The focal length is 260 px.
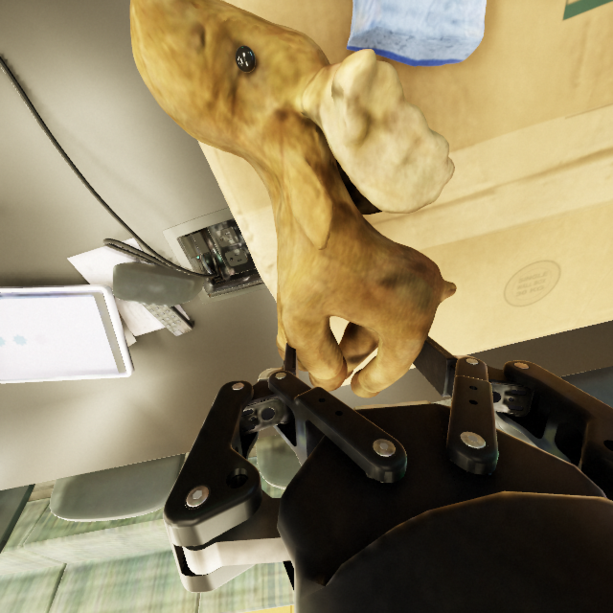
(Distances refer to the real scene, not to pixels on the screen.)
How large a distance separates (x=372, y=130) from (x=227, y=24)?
0.05 meters

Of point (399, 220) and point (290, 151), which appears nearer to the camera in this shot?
point (290, 151)

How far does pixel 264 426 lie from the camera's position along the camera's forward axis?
11.4cm

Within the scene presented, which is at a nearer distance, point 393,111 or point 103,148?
point 393,111

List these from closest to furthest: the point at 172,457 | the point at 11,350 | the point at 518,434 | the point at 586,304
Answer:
1. the point at 586,304
2. the point at 11,350
3. the point at 518,434
4. the point at 172,457

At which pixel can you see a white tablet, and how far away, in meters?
(49, 349), 0.494 meters

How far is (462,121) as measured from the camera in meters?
0.17

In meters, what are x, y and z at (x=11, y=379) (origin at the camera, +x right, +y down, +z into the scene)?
(-0.587, 0.146, 0.511)

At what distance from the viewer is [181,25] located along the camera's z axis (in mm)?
70

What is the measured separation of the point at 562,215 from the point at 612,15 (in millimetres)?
113

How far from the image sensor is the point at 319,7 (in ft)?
0.43

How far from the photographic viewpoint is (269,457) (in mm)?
869

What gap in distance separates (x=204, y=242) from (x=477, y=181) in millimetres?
419

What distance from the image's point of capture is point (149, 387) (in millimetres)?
669

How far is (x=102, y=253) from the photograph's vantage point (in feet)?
1.52

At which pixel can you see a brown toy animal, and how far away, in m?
(293,113), 0.091 m

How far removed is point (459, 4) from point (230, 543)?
22.5cm

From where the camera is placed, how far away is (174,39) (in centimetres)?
7.2

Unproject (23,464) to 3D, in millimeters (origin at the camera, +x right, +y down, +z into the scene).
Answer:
(-919, 511, 836)
